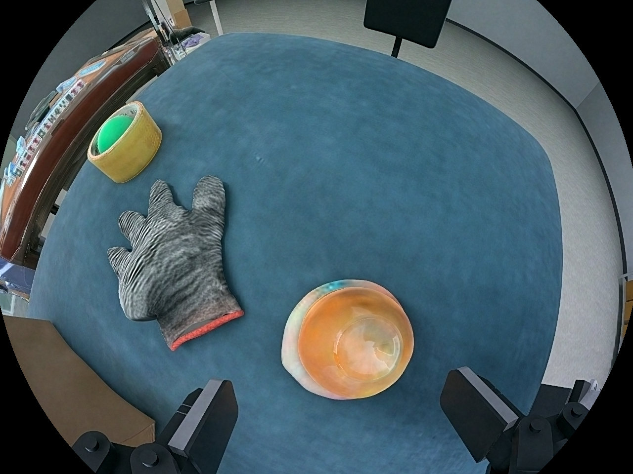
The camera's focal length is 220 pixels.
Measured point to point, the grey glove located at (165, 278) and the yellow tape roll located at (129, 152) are 0.16 m apart.
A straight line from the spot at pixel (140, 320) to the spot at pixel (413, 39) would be 1.17 m long.
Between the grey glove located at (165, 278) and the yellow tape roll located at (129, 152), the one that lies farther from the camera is the yellow tape roll.
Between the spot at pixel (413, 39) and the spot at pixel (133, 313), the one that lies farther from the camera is the spot at pixel (413, 39).
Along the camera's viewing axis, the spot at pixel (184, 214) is 0.16 m out.
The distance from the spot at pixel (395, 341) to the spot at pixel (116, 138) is 0.31 m.
